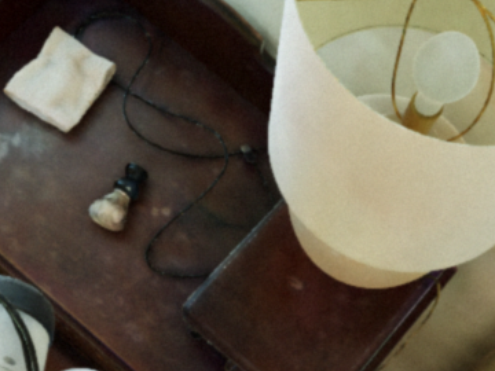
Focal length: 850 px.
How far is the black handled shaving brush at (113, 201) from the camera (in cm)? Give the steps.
True size ~ 10.7 cm
Edges: (102, 225), (133, 163)
Apparent size = sqrt((133 - 102)**2 + (225 - 163)**2) = 69 px
Depth = focal length * true size / apparent size = 850 * 10.7 / 69 = 131.8 cm
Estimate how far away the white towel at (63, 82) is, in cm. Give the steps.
True size ~ 11.0 cm
Edges: (34, 59), (91, 104)
Apparent size = sqrt((91 - 34)**2 + (104 - 59)**2) = 73 px
Depth = focal length * true size / apparent size = 850 * 11.0 / 73 = 128.1 cm
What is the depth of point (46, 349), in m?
0.83
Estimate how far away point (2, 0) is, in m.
1.29
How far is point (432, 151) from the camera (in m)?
0.63
